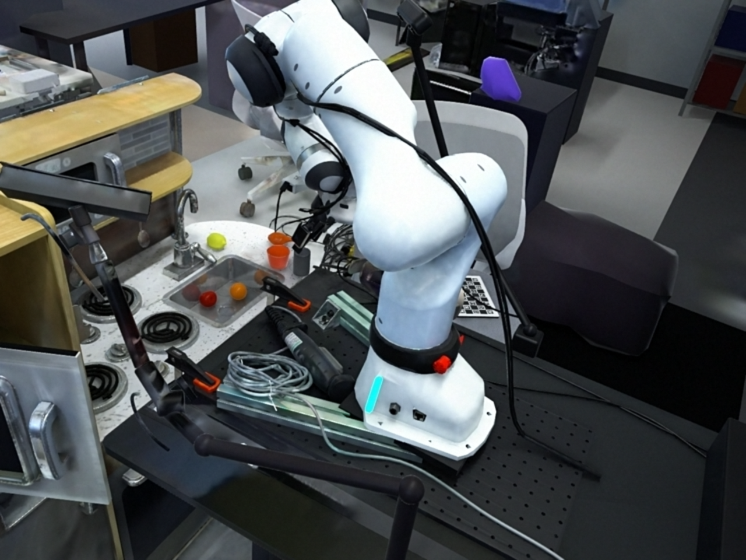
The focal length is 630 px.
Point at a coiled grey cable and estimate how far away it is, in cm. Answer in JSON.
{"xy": [282, 387], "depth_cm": 96.7}
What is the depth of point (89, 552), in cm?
119.0
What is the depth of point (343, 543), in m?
0.83
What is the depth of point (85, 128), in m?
1.14
